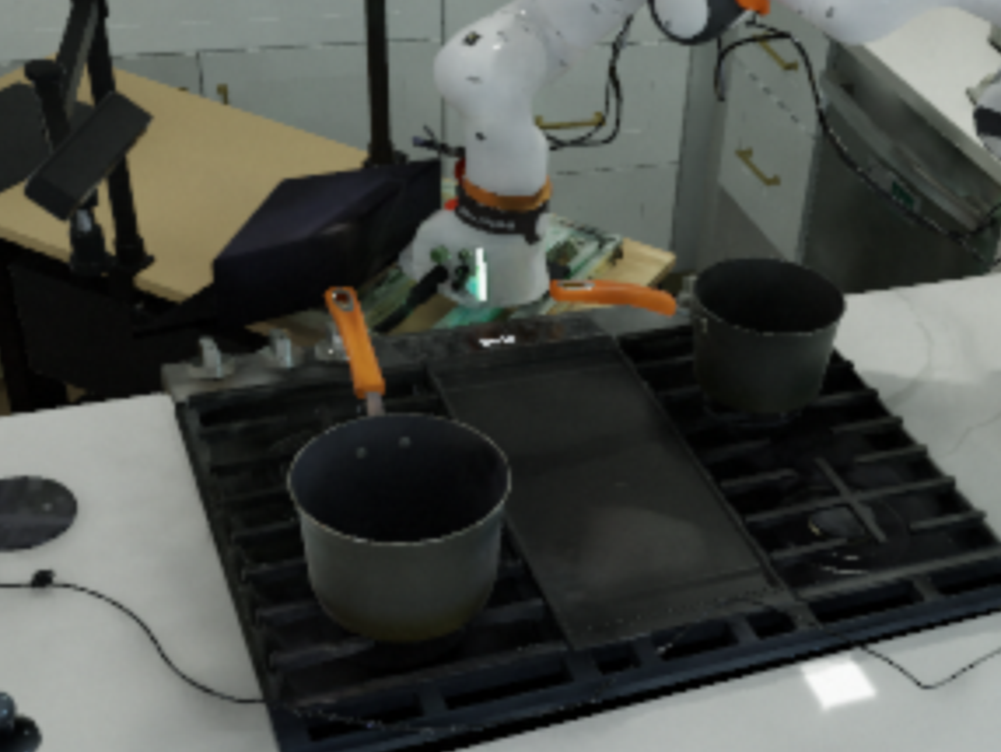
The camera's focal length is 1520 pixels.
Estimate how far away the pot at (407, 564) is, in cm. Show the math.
Physical size ≈ 19.1 cm
Edges: (298, 453), (510, 486)
Apparent size = √((510 − 298)² + (486 − 453)²) = 215 px
Depth = focal length × physical size ÷ apparent size = 1520 × 19.1 ÷ 215 = 135.0 cm
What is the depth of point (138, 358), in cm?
229.3
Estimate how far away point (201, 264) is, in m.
2.217
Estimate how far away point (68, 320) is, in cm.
230.3
